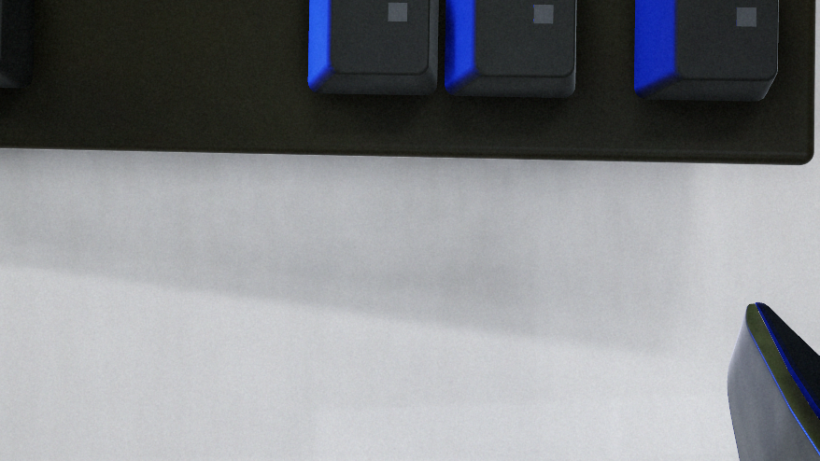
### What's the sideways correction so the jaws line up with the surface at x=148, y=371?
Left: 3.0 cm.

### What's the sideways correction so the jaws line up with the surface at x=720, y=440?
Right: 6.5 cm.

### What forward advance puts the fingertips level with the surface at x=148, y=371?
About 3.5 cm.

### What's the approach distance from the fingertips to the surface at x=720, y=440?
About 3.3 cm.

